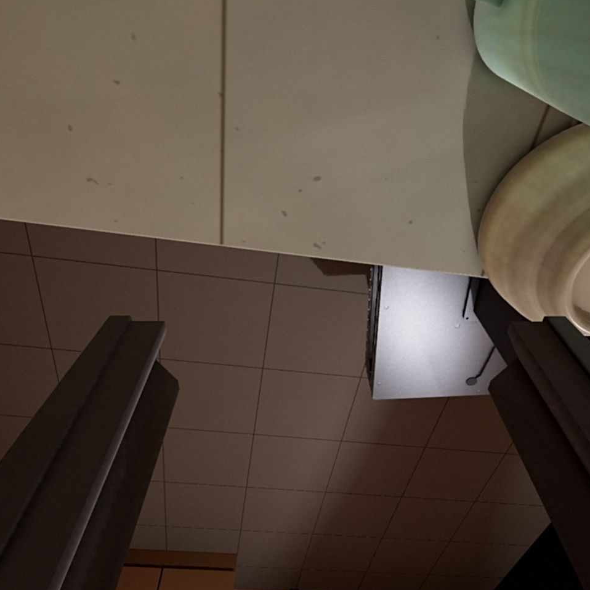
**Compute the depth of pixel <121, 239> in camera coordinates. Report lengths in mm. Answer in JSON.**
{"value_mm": 1351}

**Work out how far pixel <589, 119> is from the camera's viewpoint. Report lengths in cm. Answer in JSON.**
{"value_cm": 19.8}

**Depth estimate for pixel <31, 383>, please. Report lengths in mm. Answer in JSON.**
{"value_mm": 1682}

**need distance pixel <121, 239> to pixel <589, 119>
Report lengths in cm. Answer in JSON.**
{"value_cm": 134.2}

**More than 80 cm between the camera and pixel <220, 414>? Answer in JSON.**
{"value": true}

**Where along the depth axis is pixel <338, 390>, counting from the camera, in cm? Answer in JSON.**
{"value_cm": 172.7}

